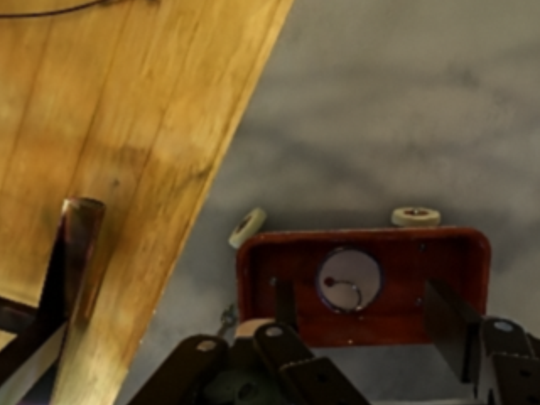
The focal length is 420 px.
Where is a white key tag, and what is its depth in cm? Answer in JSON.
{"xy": [368, 279], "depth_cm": 18.2}
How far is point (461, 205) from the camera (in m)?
0.204
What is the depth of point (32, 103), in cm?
90.7
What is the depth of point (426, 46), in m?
0.185
